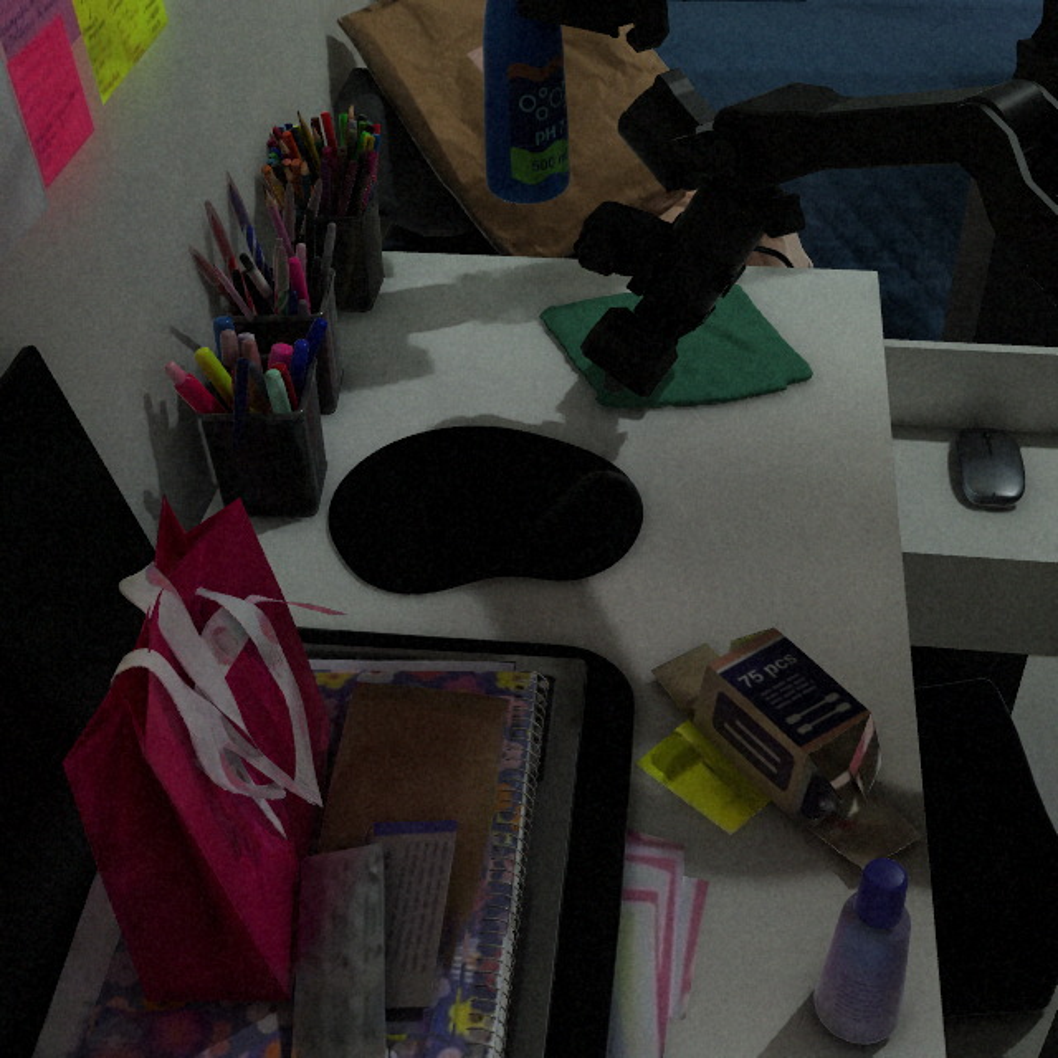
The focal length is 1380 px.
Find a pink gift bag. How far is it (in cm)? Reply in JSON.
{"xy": [215, 657], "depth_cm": 66.1}
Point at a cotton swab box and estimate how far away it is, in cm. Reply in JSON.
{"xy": [769, 731], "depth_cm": 79.5}
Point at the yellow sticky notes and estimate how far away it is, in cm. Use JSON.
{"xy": [719, 781], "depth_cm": 82.6}
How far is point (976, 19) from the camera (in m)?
1.794
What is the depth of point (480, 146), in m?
1.350
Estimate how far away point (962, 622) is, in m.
1.099
